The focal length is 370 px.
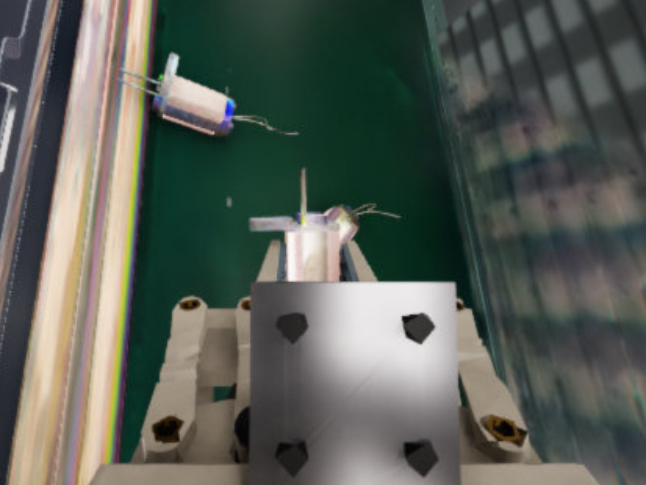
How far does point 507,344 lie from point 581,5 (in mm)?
292

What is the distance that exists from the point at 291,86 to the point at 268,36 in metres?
0.05

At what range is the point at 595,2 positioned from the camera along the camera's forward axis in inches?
12.00

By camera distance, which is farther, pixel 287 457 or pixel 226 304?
pixel 226 304

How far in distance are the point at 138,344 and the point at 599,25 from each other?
1.329 ft

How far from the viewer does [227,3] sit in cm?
27.5

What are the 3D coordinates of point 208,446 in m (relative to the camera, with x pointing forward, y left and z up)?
(0.073, 0.023, -0.040)

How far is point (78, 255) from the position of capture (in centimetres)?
17.4

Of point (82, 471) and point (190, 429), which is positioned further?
point (82, 471)

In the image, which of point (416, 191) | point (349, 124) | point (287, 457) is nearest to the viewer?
point (287, 457)

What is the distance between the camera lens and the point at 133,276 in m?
0.19

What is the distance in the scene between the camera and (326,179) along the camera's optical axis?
0.940ft

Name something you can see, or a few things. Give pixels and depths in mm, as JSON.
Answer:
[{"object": "electrical component", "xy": [319, 262], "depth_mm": 168}]

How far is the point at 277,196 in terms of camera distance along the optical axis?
0.26 m

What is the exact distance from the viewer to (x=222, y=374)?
0.376 ft

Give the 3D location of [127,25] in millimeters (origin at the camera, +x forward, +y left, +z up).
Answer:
(220, 125, 139)

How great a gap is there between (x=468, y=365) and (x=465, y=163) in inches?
12.80

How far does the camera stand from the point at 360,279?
5.48 inches
